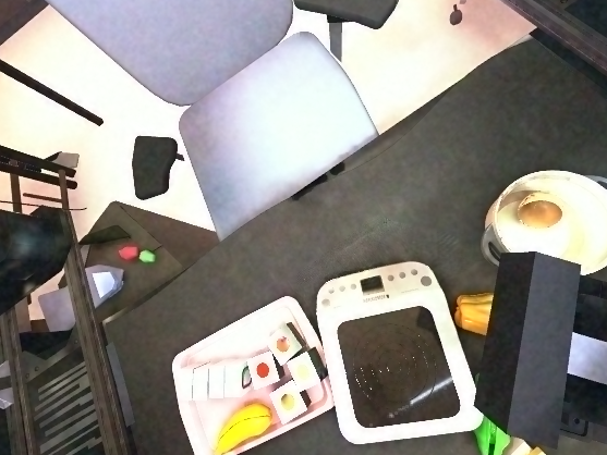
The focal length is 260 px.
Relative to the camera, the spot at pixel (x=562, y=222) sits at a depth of 294 millimetres.
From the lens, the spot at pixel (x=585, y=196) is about 264 millimetres away.
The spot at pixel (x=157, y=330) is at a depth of 439 millimetres.
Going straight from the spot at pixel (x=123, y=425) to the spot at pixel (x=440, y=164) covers 607 millimetres.
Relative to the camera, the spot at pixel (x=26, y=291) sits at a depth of 507 millimetres.
